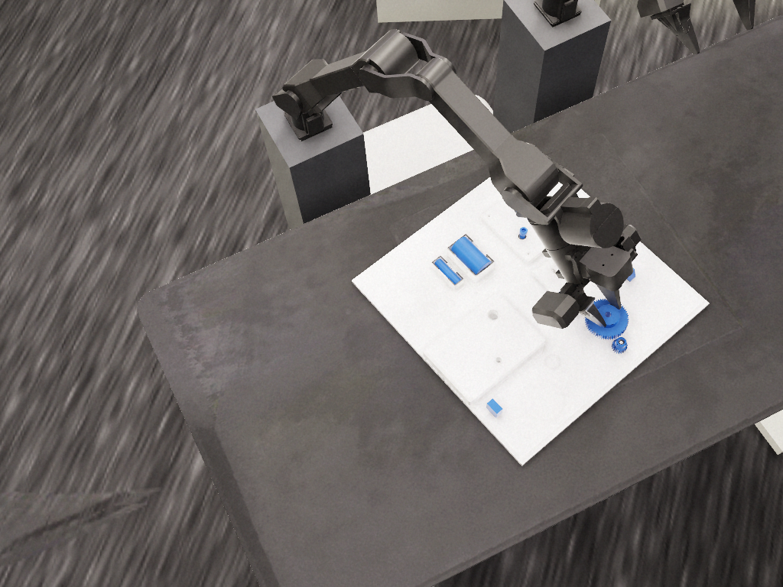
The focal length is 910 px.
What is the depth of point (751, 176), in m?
1.479
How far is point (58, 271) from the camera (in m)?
2.314
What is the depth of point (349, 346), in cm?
137.8
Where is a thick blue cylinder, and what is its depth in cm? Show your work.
Position in the image: (468, 255)
Endpoints: (456, 241), (483, 268)
Span in pixels = √((483 − 456)² + (268 − 241)²) = 38 px
Actual span ≈ 6.0 cm
Distance from the camera = focal length × actual span / span in pixels = 910 × 6.0 / 38 = 143.7 cm
